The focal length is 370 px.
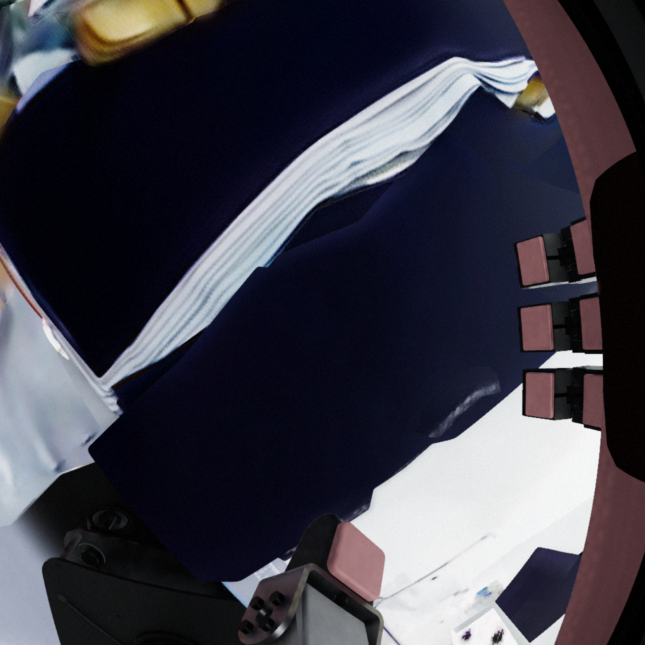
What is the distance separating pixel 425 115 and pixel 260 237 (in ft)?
0.634

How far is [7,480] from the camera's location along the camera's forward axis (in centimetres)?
41.9

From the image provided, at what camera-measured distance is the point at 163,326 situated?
11.30 inches

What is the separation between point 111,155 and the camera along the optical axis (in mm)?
253

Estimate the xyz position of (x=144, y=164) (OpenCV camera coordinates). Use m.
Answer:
(-0.144, -0.132, 0.262)

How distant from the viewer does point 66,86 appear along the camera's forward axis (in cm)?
22.8

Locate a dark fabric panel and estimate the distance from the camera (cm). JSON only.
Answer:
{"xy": [414, 309], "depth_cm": 32.1}

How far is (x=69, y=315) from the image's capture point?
270 millimetres

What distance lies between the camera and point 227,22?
263 millimetres

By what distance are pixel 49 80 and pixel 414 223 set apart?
1.214 feet

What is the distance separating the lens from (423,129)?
304 millimetres

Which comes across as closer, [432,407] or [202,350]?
[202,350]

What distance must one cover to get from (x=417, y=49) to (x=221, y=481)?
0.443 meters

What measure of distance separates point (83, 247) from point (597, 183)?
333mm

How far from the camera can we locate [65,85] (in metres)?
0.228

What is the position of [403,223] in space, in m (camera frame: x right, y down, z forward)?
(0.072, -0.088, 0.316)

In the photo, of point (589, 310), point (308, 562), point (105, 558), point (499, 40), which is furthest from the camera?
point (105, 558)
